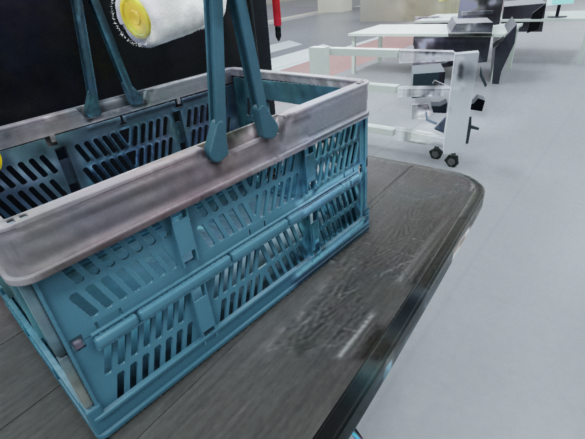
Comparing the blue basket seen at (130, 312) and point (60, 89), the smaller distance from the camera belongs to the blue basket seen at (130, 312).
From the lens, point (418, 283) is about 34 cm away.
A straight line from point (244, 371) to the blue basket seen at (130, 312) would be 9 cm long.
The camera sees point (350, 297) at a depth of 33 cm.
